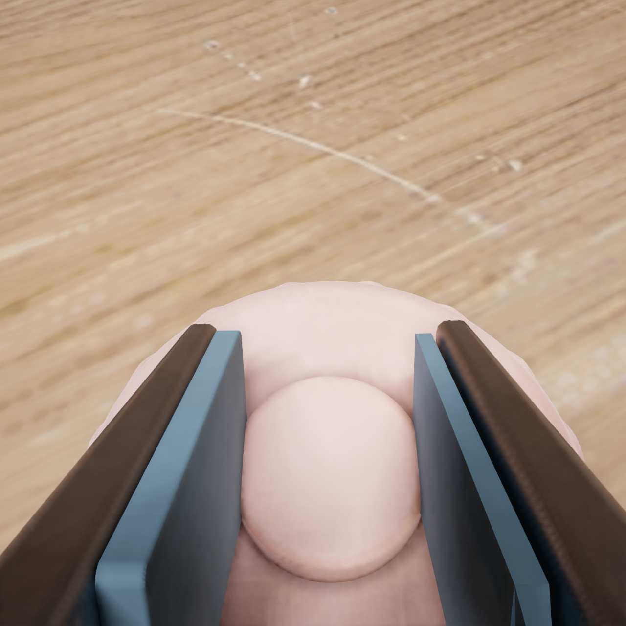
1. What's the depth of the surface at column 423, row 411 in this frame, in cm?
6.9
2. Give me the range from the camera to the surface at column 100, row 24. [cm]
21.8
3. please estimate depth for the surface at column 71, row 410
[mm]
138
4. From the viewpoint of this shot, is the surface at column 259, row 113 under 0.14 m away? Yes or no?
no
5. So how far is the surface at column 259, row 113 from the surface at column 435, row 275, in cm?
8.0
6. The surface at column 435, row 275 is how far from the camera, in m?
0.156
